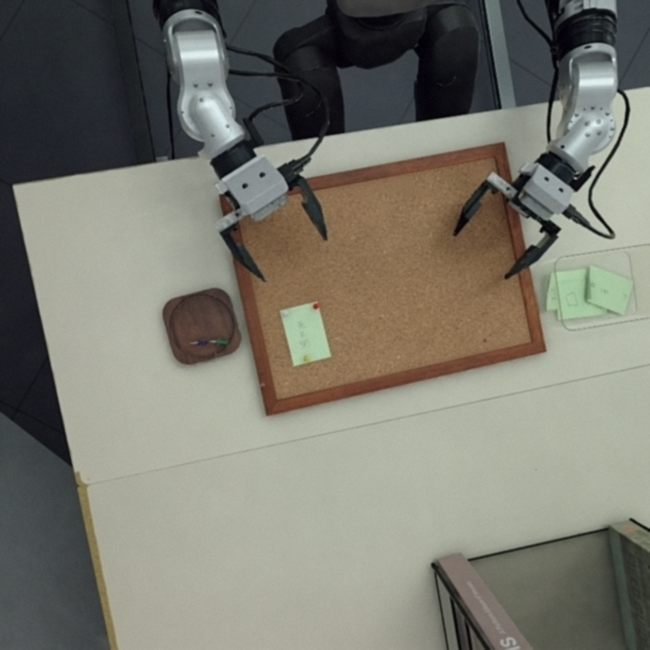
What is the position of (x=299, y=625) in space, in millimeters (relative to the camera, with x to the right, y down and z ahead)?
(-35, 409, 715)

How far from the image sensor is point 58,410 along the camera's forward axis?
1.423 metres

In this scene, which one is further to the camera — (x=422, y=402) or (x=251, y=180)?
(x=422, y=402)

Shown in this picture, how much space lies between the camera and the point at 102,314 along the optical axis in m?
0.688

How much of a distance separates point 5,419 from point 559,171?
1.431 m

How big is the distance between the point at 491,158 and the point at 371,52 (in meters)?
0.241

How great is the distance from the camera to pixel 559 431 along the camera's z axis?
75.2 centimetres

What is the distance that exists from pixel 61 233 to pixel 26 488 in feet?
2.605

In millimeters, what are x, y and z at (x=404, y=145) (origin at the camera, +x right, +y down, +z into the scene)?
(111, -248, 727)

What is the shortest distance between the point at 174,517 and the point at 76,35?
1.348 m

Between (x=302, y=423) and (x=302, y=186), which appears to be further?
(x=302, y=423)

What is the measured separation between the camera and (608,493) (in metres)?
0.760

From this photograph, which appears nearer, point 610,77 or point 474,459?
point 610,77

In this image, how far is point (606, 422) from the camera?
759 millimetres

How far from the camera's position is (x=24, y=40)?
55.36 inches

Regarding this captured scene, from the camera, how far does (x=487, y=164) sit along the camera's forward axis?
72.6 centimetres

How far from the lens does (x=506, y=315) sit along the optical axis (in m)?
0.730
